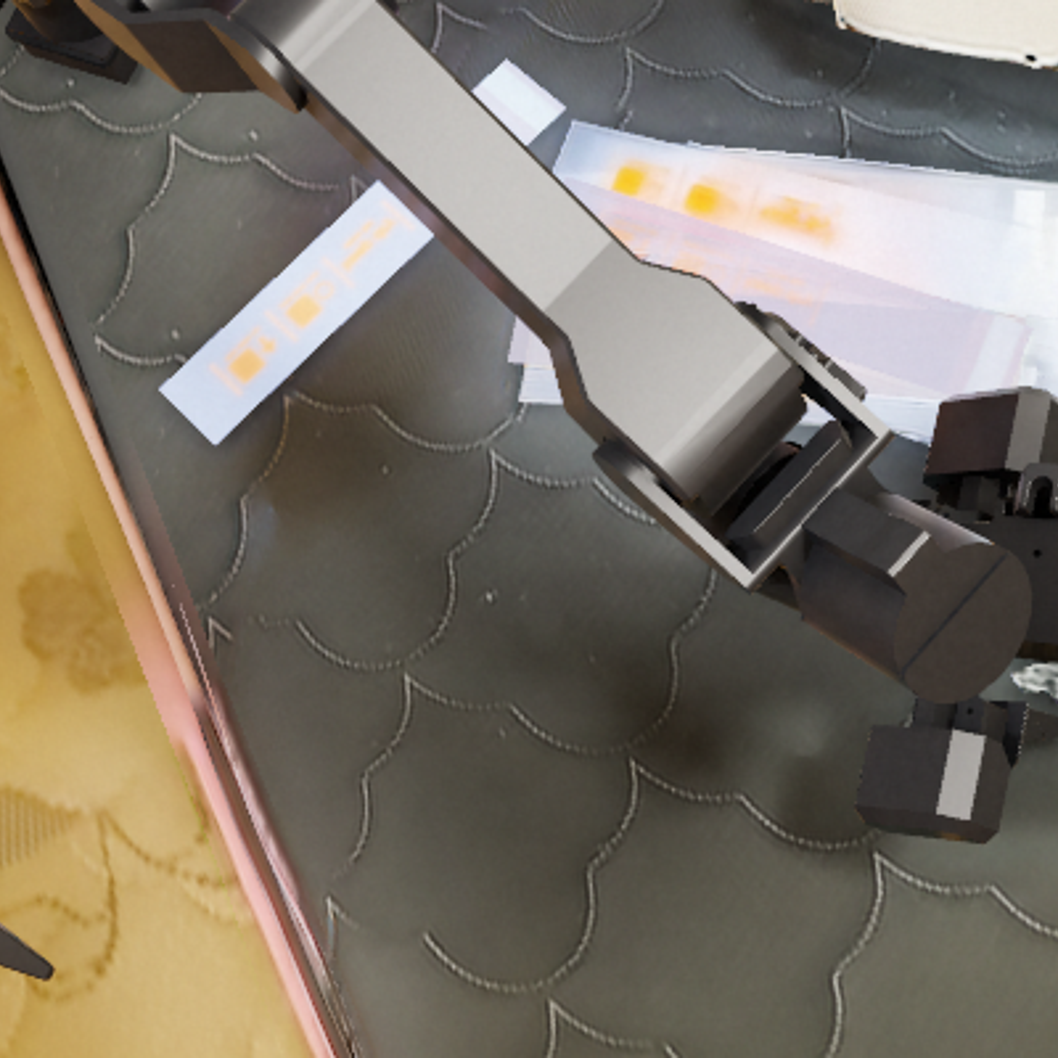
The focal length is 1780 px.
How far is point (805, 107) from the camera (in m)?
0.904
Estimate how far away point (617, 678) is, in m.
0.826
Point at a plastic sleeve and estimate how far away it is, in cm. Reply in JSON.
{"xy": [784, 215], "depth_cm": 87.7}
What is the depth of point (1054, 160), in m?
0.879
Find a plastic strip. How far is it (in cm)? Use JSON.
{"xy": [260, 358], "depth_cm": 89.2}
